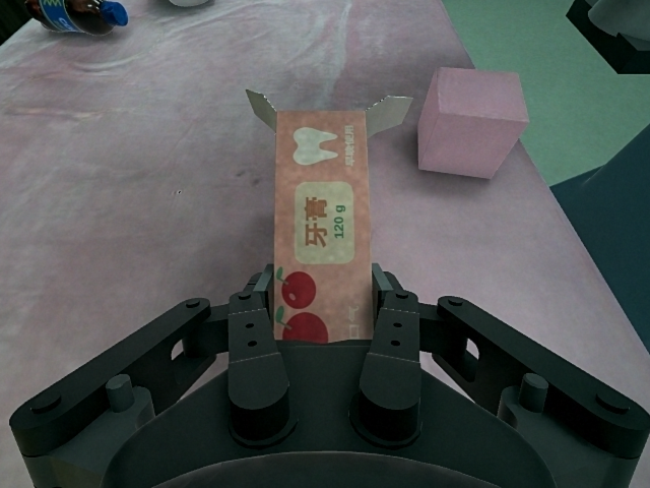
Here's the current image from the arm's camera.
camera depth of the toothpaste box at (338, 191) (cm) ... 14
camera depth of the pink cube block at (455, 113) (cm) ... 23
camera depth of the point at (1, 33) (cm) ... 69
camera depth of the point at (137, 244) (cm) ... 24
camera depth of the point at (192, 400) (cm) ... 6
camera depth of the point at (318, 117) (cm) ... 15
